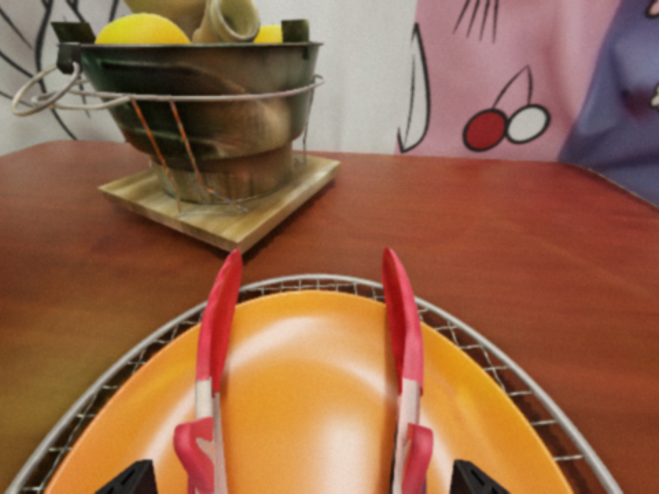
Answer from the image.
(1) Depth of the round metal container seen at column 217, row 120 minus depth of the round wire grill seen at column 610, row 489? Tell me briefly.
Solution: 0.081 metres behind.
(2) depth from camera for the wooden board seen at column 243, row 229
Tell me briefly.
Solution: It's roughly 0.231 metres from the lens.
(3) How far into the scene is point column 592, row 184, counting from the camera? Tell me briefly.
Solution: 0.409 metres.
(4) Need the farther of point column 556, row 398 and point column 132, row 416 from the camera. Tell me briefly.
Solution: It's point column 556, row 398.
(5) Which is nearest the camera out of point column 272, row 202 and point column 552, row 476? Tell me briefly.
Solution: Point column 552, row 476, it seems.
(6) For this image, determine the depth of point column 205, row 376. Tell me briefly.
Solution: 0.108 metres.
